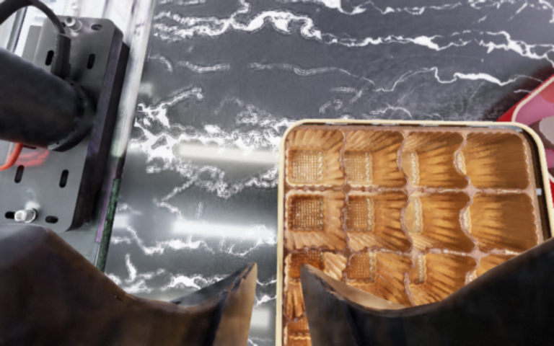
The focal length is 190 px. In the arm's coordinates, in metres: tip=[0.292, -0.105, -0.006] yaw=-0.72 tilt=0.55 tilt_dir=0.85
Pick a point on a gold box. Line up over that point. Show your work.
Gold box: pixel (547, 220)
Spot straight below the gripper: (278, 251)
Offset right in the image: about 0.182 m
Offset up in the image: about 0.023 m
Image right, in the arm's axes = (cos(yaw), sin(yaw)) = (cos(-0.72), sin(-0.72)) = (0.752, -0.659)
Image up, in the arm's axes = (-sin(yaw), cos(yaw)) = (0.659, 0.752)
Move = offset right * image right + offset up * image up = 0.182 * (0.752, -0.659) + 0.023 * (0.659, 0.752) = (0.152, -0.103) m
New position = tip + move = (0.292, -0.105) + (0.152, -0.103) = (0.444, -0.208) m
Distance to move = sqrt(0.152^2 + (-0.103)^2) = 0.184 m
Lined up before the move (within 0.02 m)? 0.184 >= 0.02, so no
